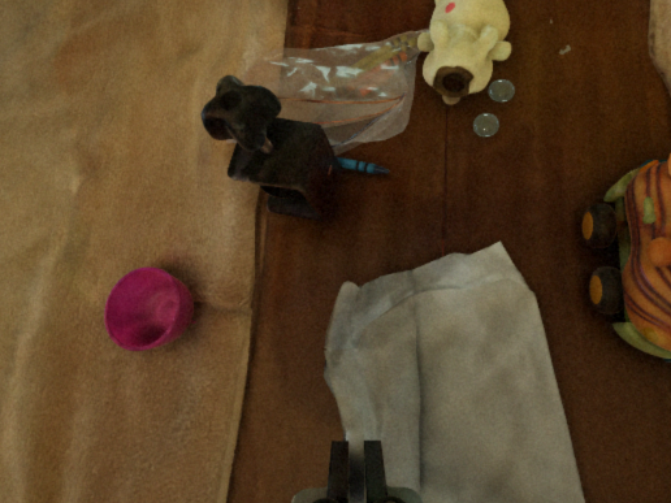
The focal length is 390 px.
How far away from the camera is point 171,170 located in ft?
1.155

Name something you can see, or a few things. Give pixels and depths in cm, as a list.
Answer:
- pink cup (143, 319): 31.8 cm
- pale yellow toy (470, 25): 28.5 cm
- black clamp (234, 109): 21.2 cm

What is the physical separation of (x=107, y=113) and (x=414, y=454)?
15.40 inches

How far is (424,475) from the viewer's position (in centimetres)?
24.9

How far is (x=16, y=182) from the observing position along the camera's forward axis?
1.281 feet

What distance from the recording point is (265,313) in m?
0.307

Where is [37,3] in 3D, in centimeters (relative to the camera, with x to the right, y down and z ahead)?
(-33.4, -28.0, 45.1)

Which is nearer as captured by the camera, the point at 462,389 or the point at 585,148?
the point at 462,389

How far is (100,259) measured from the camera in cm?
34.2

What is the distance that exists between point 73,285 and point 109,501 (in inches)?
6.68

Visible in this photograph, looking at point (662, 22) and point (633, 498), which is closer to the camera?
point (633, 498)

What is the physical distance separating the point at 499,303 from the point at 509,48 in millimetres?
189

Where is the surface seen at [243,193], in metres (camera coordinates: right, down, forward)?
(-0.072, -0.047, 0.316)

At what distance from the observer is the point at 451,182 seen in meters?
0.298

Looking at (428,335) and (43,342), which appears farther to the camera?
(43,342)

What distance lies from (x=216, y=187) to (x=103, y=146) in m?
0.150

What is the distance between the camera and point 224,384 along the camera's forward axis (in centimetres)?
29.1

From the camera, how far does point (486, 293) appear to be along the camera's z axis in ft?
0.878
